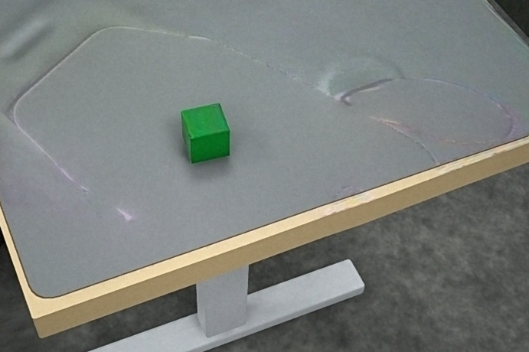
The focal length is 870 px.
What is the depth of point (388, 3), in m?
1.043
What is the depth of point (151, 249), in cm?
83.4
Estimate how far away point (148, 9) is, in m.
1.032
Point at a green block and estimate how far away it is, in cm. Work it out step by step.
Location: (199, 125)
Edge pixels: (200, 107), (211, 159)
Apparent size = √((211 − 200)² + (159 − 107)²) = 53 px
Physical size ≈ 5.4 cm
Distance from the camera = focal length × physical size / apparent size = 870 × 5.4 / 53 = 88.6 cm
